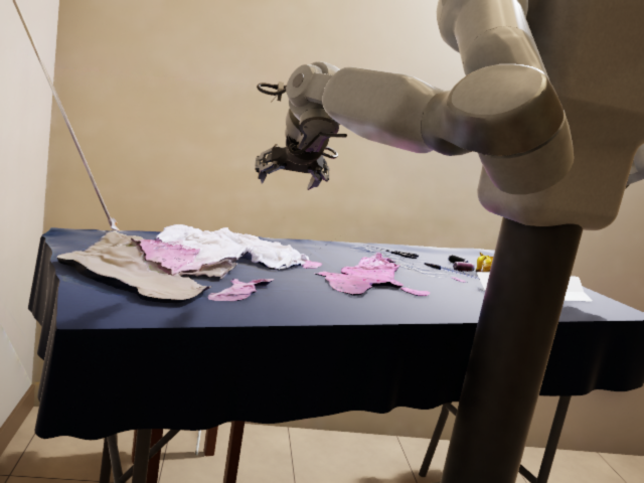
What is the depth value of the pink spotted cloth at x=348, y=283? In mm, please. Tell me briefly. Depth: 1299 millimetres.
The white crumpled cloth at x=254, y=250 vs the pink scrap at x=238, y=287: is the first one farther from the camera? Yes or no? Yes
What distance is the beige cloth at x=126, y=266 from the camera at? In mm, please. Tell me briefly. 1166 millimetres.
Estimate the camera's range to the spot at x=591, y=269. In mm, please. Tell me briefly. Estimated at 2179 millimetres.
Measure the pink spotted cloth at x=348, y=283 to the pink scrap at x=238, y=287, straight line. In mm, please. Tell me briefly. approx 257 millimetres
In this picture, how far from the camera is the spot at x=567, y=102? In mm, please. Tell me briefly. Roughly 855 millimetres from the viewpoint.
What's the camera's distance to the spot at x=515, y=265? In mm, please. Answer in a sentence. The camera is 999 millimetres from the spot at x=515, y=265.
